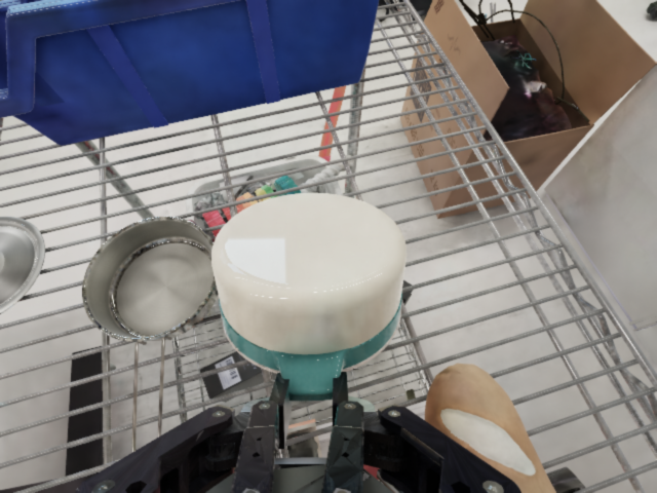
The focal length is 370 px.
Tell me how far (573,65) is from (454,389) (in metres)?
1.054

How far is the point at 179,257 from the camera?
30.7cm

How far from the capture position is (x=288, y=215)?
243 mm

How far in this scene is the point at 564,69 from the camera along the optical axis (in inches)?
37.84

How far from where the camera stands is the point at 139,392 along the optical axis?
10.29 inches

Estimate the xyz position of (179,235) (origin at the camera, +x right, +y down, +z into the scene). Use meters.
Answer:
(-0.127, -0.009, 0.310)

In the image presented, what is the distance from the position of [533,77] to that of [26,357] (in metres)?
1.588

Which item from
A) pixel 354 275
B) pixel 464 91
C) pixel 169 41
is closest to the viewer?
pixel 354 275

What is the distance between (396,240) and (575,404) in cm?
98.5

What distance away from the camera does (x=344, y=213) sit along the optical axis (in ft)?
0.805

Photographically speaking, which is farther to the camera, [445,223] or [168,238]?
[445,223]

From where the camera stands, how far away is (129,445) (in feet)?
2.873

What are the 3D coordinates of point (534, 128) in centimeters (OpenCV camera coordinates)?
(54.2, -31.0, 96.3)

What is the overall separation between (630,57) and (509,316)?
2.186 feet

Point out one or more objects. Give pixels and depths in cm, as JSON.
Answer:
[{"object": "white pot", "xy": [335, 280], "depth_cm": 18.9}, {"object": "silver steel pot", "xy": [128, 299], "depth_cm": 29.1}]

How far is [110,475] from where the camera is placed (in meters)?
0.115

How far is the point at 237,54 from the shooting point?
320 mm

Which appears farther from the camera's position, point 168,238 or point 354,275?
point 168,238
